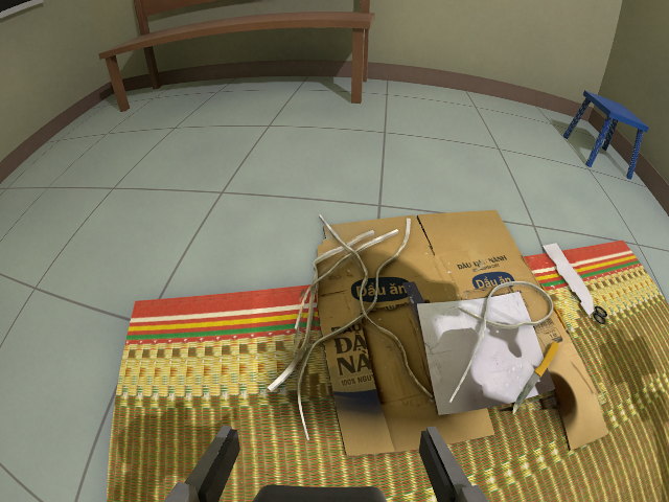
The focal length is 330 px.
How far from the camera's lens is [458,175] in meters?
1.078

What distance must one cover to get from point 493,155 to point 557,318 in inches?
30.84

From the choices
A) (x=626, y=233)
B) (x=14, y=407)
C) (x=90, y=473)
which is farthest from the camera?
(x=626, y=233)

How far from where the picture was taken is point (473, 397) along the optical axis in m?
0.545

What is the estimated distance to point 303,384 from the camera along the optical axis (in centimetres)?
58.4

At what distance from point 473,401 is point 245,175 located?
0.948 metres

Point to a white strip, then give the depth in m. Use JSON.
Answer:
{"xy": [283, 377], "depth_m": 0.583}

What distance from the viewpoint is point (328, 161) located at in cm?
112.3

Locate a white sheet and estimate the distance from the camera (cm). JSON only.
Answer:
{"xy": [514, 364], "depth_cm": 58.5}

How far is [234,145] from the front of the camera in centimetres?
122.5

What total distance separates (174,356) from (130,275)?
0.991ft

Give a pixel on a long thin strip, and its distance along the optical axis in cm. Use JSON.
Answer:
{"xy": [484, 320], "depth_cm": 63.7}

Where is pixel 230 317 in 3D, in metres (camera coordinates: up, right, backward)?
(-0.146, -0.228, -0.685)

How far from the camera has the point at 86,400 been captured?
518 mm

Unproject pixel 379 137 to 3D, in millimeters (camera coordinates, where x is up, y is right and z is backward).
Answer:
(456, 183, -1258)

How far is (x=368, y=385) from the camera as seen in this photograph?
0.573 meters

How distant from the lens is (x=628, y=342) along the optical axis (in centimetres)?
59.3

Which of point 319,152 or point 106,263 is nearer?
point 106,263

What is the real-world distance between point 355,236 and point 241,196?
0.402 metres

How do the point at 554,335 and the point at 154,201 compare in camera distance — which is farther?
the point at 154,201
